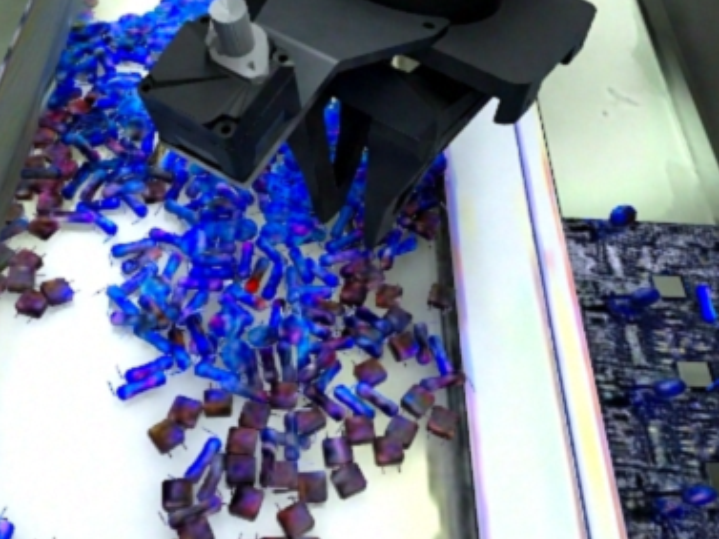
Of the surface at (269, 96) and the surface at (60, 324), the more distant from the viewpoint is the surface at (60, 324).
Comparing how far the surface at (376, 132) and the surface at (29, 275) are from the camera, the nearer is the surface at (376, 132).
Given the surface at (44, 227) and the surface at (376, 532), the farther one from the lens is the surface at (44, 227).
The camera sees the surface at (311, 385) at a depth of 0.295 m.
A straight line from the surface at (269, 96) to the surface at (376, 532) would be 0.160 m long.
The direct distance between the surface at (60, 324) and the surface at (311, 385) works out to 0.099 m.
